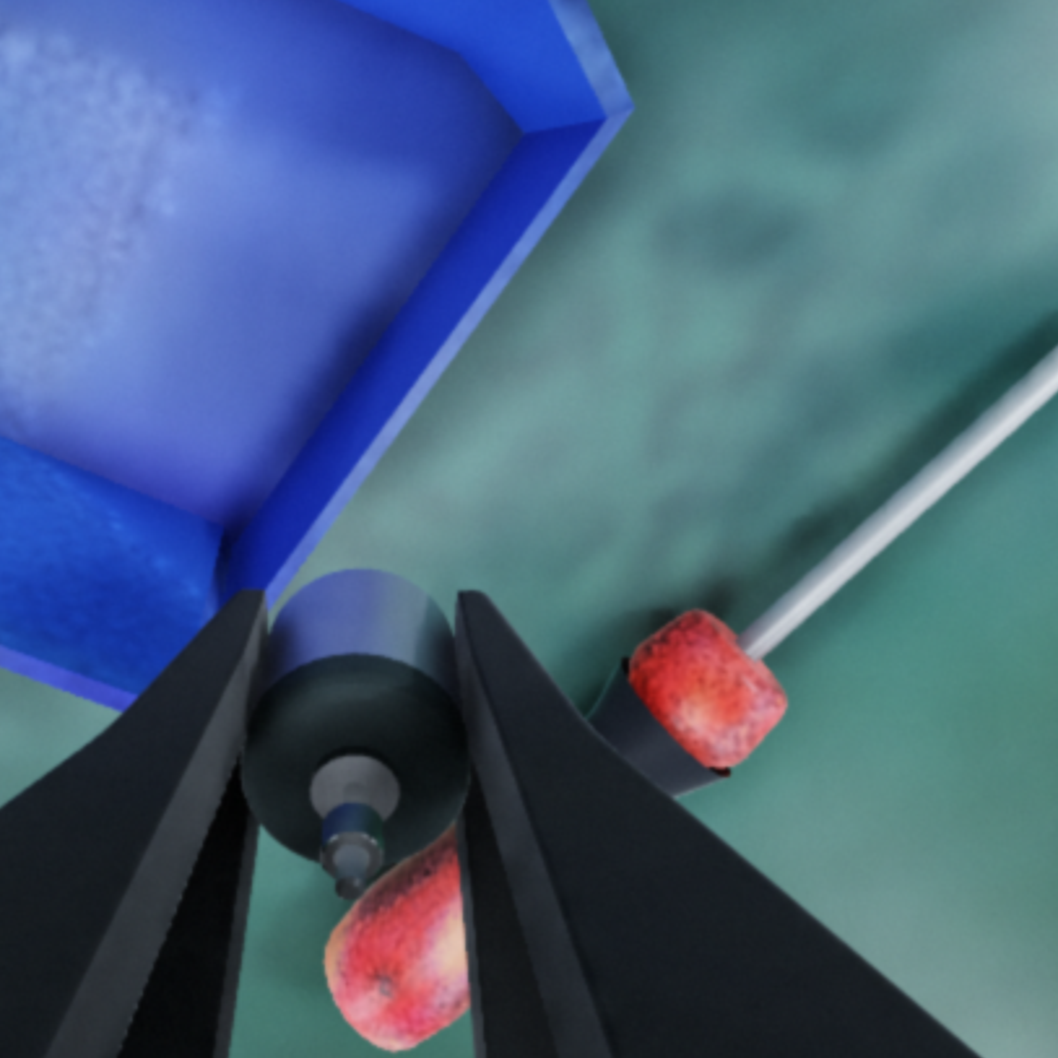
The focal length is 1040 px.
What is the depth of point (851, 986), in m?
0.052
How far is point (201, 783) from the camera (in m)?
0.078
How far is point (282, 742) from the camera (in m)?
0.093
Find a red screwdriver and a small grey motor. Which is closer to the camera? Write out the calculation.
Red screwdriver: pixel (671, 736), depth ≈ 18.2 cm
Small grey motor: pixel (365, 734), depth ≈ 9.3 cm
Compare the depths: 9.3 < 18.2
Answer: small grey motor
